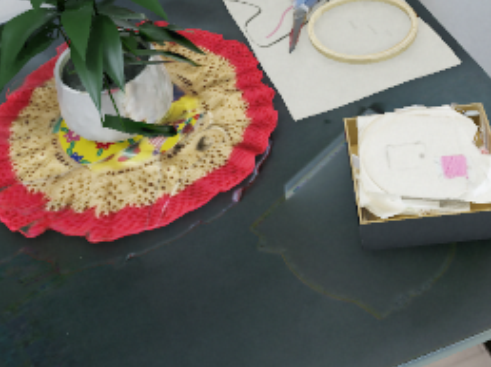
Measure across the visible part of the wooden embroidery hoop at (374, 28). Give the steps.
Physical size ≈ 15.7 cm
Opposite edges: (308, 28), (418, 28)
Size in the image = 418 − 308 = 110 px
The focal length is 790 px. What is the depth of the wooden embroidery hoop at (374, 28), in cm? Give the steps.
Distance from the camera = focal length × physical size ÷ size in the image = 790 × 15.7 ÷ 110 = 112.8 cm
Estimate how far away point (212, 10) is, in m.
1.231
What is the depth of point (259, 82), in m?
1.080
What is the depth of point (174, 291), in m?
0.848
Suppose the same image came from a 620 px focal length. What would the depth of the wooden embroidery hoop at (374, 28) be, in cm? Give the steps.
Distance from the camera = focal length × physical size ÷ size in the image = 620 × 15.7 ÷ 110 = 88.5 cm
